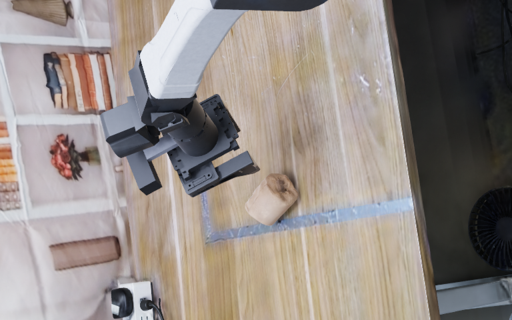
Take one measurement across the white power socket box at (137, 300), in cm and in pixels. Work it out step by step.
Actual size: about 10.0 cm
Edges: (111, 300), (160, 300)
Size in the image = 160 - 111 = 49 px
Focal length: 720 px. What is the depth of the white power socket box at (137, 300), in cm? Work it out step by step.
Depth = focal length * actual size / size in the image = 720 * 10.0 / 49 = 146.9 cm
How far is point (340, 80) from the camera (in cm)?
111.5
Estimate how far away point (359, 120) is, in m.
1.08
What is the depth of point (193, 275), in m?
1.38
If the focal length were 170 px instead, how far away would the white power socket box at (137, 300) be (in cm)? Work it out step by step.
Depth = focal length * actual size / size in the image = 170 * 10.0 / 49 = 34.7 cm
